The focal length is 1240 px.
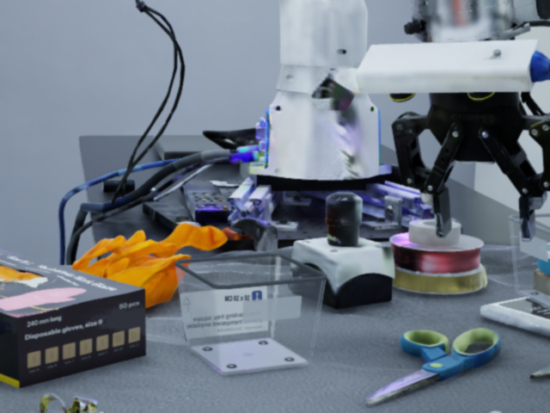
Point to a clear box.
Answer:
[222, 298]

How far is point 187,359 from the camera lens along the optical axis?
3.395 feet

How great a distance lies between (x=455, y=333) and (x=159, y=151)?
119.1 centimetres

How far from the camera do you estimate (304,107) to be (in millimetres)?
1547

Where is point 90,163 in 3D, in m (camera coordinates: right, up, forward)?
(-0.319, 0.075, 2.150)

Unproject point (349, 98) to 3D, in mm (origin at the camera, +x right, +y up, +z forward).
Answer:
(92, 134, 1546)

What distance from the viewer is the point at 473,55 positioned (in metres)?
0.914

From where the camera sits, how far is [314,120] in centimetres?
154.4

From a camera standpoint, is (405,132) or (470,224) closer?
(405,132)

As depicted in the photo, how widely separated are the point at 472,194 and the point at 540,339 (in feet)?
2.596

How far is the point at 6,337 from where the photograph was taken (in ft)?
3.130

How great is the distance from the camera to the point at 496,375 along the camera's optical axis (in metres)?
1.010

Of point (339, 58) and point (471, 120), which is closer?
point (471, 120)

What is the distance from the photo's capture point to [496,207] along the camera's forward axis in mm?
1787

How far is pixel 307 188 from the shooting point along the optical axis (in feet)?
5.288

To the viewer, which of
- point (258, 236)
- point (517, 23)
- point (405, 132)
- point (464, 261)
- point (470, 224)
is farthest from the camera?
point (470, 224)

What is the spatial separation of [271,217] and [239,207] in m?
0.122

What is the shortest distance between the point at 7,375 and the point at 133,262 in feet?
0.925
